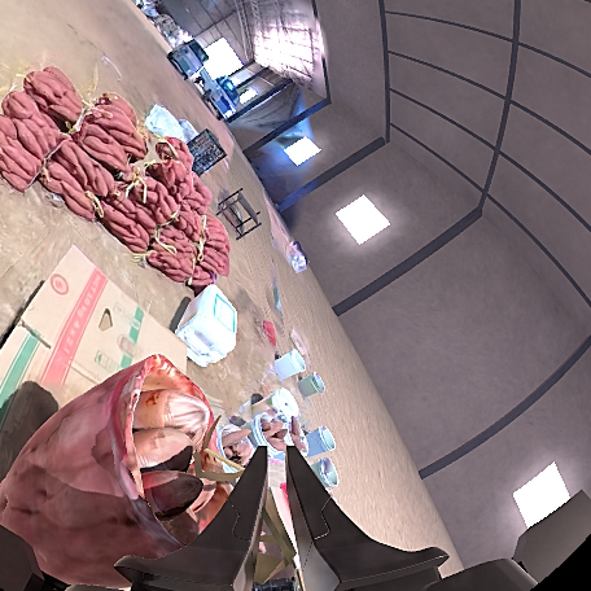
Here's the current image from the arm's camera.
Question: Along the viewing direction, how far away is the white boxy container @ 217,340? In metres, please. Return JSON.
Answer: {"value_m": 1.317}

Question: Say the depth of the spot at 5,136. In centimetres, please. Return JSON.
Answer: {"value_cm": 56.3}

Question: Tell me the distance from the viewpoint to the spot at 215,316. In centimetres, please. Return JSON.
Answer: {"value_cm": 130.9}

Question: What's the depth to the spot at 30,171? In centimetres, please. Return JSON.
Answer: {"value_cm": 70.6}

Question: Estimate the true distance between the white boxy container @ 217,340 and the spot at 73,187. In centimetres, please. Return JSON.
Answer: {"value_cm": 93.4}

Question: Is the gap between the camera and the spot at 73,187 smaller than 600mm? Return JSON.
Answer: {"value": false}

